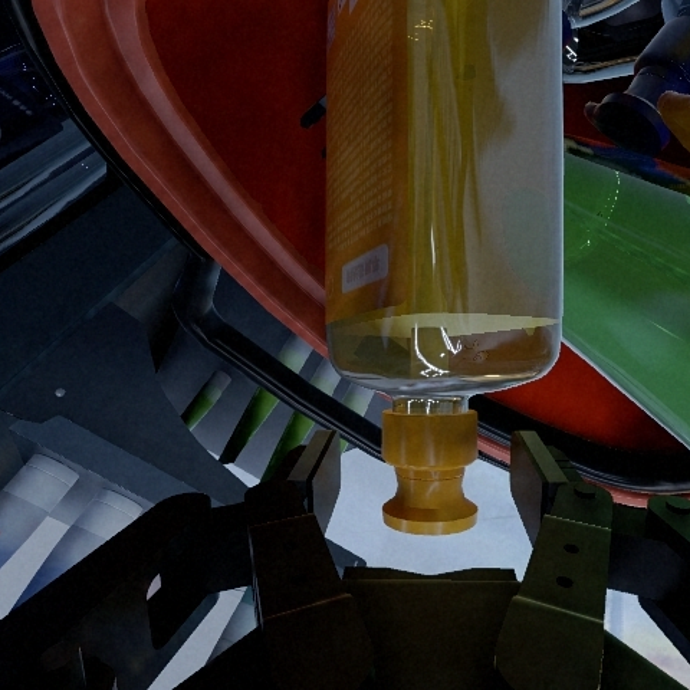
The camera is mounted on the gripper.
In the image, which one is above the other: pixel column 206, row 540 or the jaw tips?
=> the jaw tips
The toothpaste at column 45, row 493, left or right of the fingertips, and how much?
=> left 261mm
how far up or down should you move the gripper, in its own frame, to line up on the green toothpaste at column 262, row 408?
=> down 99mm
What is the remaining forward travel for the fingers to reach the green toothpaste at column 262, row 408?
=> 334mm
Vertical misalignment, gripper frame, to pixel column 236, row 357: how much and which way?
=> up 7mm
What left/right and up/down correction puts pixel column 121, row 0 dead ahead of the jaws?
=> left 91mm / up 140mm
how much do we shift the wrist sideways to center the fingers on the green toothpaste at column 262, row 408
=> left 169mm
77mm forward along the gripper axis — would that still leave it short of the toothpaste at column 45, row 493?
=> yes
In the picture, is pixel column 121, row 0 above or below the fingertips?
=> above
